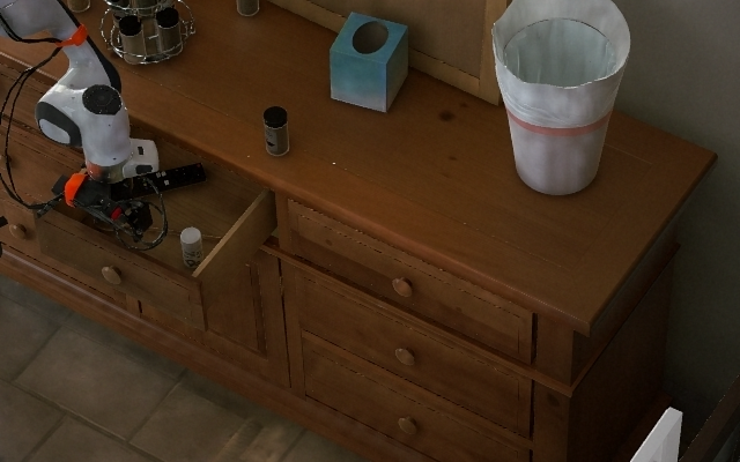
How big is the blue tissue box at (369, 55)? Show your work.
Real size ~ 16.9 cm
Edges: (357, 105), (379, 18)
Apparent size = sqrt((379 - 357)**2 + (105 - 18)**2) = 90 px
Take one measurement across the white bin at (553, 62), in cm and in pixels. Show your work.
Real size ~ 19.4 cm
Edges: (503, 97), (614, 97)
Apparent size = 614 - 503 = 111 px
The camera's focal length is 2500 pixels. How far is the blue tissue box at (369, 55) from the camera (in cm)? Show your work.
Distance = focal length * real size / apparent size = 2500 * 16.9 / 90 = 469.4 cm
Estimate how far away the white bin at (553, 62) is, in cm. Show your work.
Distance = focal length * real size / apparent size = 2500 * 19.4 / 111 = 436.9 cm
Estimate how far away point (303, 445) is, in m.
5.26
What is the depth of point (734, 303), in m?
4.93
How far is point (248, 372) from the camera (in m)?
5.23
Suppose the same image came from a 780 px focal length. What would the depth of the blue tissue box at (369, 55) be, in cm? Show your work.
Distance = focal length * real size / apparent size = 780 * 16.9 / 90 = 146.5 cm
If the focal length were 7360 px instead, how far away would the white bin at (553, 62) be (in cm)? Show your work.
Distance = focal length * real size / apparent size = 7360 * 19.4 / 111 = 1286.3 cm
